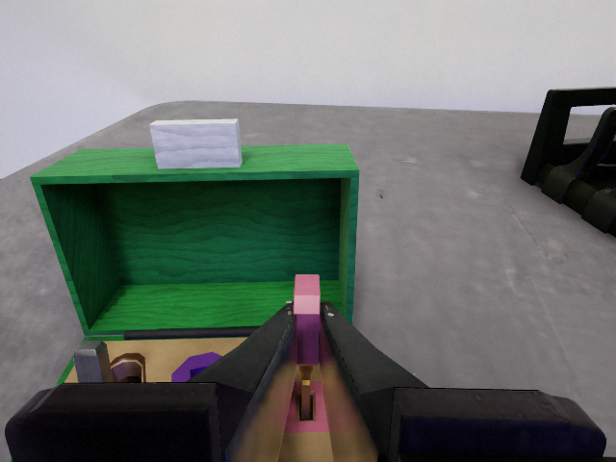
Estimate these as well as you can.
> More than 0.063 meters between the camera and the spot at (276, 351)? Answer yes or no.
Yes.
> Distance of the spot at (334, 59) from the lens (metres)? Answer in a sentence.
The spot at (334, 59) has a depth from the camera of 0.552 meters.
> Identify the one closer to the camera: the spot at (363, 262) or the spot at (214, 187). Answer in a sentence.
Weighing the spot at (363, 262) against the spot at (214, 187) for camera distance, the nearer is the spot at (214, 187).
